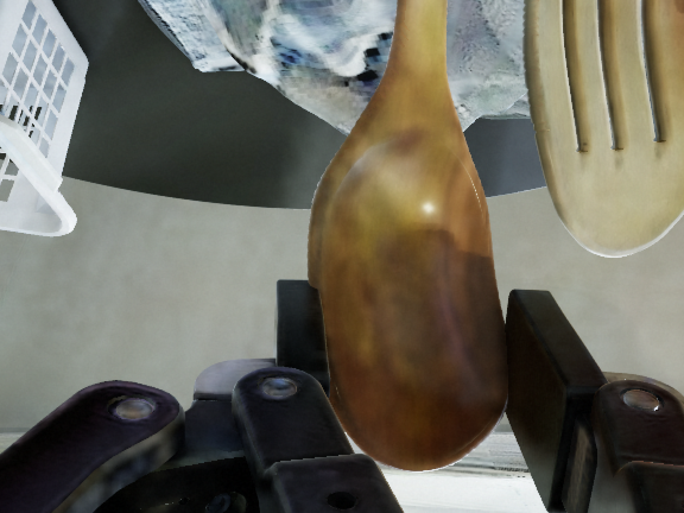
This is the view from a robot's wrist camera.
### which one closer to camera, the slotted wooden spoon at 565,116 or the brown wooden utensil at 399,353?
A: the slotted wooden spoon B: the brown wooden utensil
B

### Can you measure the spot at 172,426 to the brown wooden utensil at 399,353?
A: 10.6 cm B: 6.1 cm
B

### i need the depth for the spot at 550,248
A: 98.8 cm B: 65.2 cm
A

